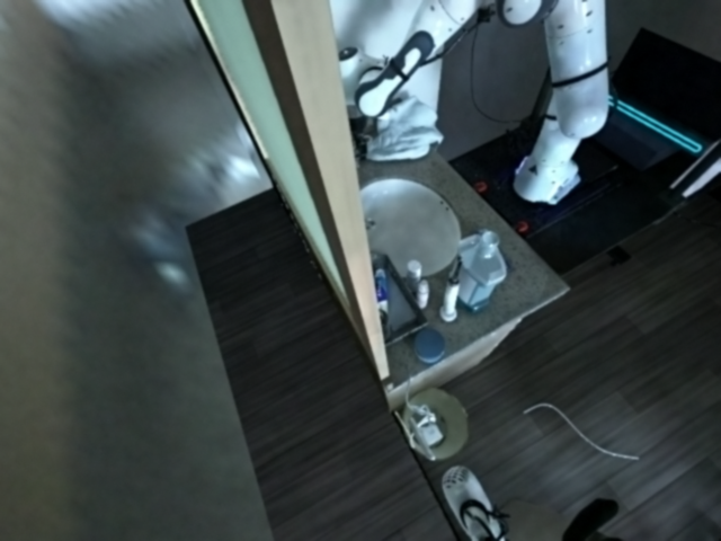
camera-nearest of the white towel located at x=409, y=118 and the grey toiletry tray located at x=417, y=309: the grey toiletry tray
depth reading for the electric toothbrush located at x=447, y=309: 834 mm
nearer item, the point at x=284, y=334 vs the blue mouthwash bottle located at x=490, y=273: the blue mouthwash bottle located at x=490, y=273
